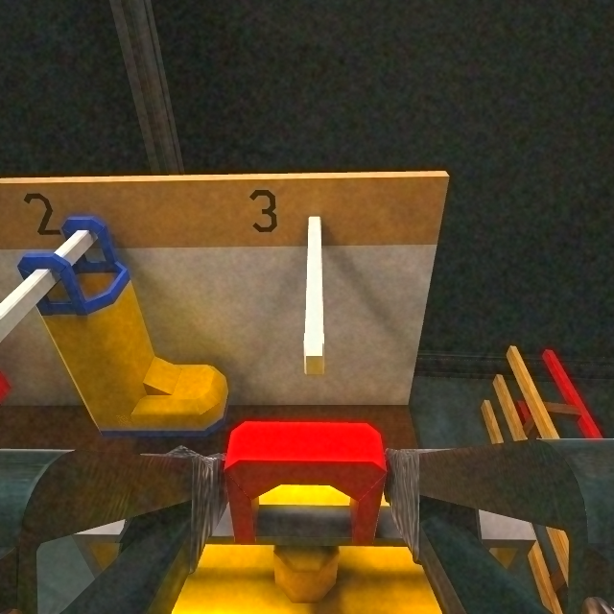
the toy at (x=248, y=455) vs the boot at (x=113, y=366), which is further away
The boot
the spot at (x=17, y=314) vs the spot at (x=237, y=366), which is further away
The spot at (x=237, y=366)
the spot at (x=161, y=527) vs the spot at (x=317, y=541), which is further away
The spot at (x=317, y=541)
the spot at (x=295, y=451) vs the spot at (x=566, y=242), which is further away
The spot at (x=566, y=242)
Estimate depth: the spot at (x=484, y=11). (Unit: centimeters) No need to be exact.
27cm
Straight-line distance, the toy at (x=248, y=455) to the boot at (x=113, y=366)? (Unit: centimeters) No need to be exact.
21cm
